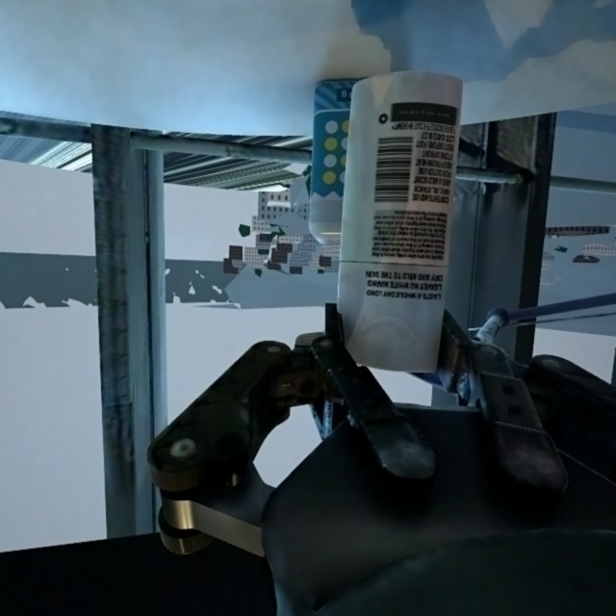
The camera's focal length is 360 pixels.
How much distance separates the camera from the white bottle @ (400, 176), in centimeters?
Maybe 14.0 centimetres.
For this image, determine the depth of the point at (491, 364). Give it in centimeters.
Estimated at 11.7 centimetres.
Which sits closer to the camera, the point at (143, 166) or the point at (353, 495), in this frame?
That would be the point at (353, 495).
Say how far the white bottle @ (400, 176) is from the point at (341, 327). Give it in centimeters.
Roughly 6.4 centimetres.
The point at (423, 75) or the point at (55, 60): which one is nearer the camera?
Looks like the point at (423, 75).
